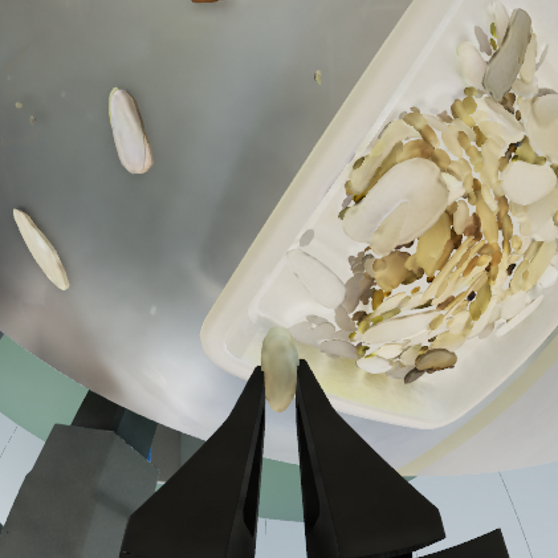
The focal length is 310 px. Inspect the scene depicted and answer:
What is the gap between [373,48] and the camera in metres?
0.101

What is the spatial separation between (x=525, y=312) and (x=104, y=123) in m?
0.276

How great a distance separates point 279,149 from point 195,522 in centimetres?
13.3

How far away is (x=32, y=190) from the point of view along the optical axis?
0.439ft

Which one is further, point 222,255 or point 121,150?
point 222,255

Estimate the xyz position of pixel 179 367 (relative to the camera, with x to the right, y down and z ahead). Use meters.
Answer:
(-0.069, 0.064, 0.204)

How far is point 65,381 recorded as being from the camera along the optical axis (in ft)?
4.862

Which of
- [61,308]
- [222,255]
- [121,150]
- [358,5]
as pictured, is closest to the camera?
[358,5]

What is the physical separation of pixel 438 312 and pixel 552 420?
1.574 ft

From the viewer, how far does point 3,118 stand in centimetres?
10.9

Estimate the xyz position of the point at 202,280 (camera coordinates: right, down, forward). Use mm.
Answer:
(-42, 1, 164)

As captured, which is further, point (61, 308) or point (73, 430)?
point (73, 430)

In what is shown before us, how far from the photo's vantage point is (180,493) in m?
0.050

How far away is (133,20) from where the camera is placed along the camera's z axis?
0.091 metres

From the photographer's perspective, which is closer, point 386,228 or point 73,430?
point 386,228

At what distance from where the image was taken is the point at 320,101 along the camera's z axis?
115 millimetres

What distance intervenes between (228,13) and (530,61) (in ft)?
0.473

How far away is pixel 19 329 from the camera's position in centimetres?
19.8

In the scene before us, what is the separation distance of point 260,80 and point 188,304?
12.5 centimetres

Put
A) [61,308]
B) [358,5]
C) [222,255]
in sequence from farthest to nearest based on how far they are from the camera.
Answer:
[61,308] > [222,255] > [358,5]

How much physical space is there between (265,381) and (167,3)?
0.163 meters

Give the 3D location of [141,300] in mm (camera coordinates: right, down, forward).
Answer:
(-83, 15, 172)

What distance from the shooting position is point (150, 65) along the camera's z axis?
10.4cm
